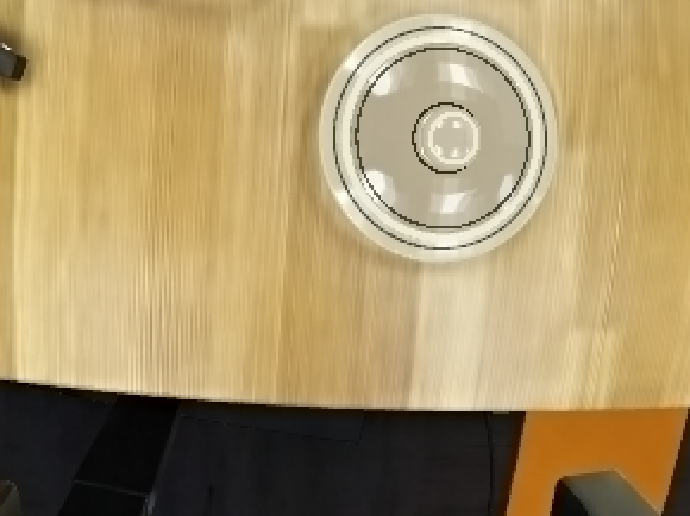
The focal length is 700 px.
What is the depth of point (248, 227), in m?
0.26
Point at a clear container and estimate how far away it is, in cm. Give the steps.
Pixel: (427, 110)
Endpoints: (437, 14), (437, 261)
Apparent size = 261 − 14 = 247 px
Physical size ≈ 9.2 cm
Depth = focal length × physical size / apparent size = 700 × 9.2 / 247 = 26.1 cm
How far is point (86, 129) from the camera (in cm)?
26.1
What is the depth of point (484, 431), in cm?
104.2
